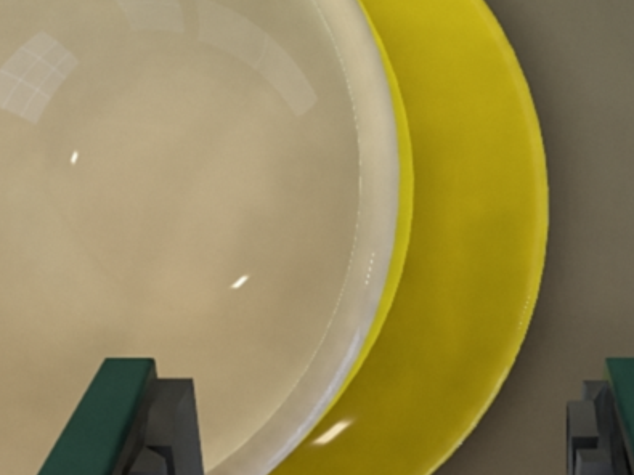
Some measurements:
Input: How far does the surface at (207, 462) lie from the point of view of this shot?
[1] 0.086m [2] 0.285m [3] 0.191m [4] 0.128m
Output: 4
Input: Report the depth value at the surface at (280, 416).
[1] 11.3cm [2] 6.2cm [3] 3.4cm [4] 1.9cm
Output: 1
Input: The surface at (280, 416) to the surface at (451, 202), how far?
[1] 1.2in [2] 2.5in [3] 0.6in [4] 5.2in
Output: 2
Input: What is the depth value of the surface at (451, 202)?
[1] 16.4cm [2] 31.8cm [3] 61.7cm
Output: 1
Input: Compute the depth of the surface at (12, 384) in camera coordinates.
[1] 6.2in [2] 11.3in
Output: 1
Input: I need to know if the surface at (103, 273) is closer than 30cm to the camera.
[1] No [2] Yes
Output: 2
